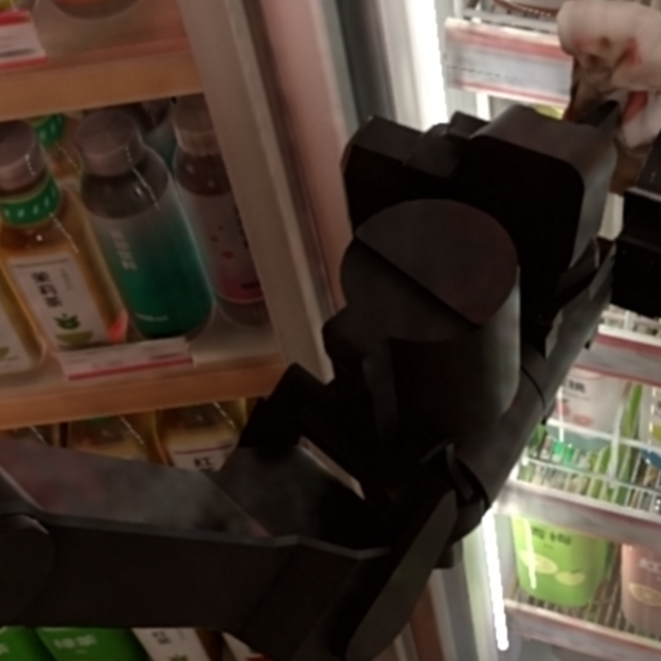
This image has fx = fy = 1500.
### Does the spot at (112, 434) sit beyond the 70 cm mark from the camera? Answer yes or no.
Yes

### Tell me the distance from the camera to the spot at (408, 470). Give it in cm. Leave out the unit.
49.6

### Using depth, how far is the spot at (556, 375) from the spot at (408, 470) (cm)? Leave out the unit.
9.1

### Camera-wise, the spot at (216, 638) or the spot at (388, 336), which is closer?
spot at (388, 336)

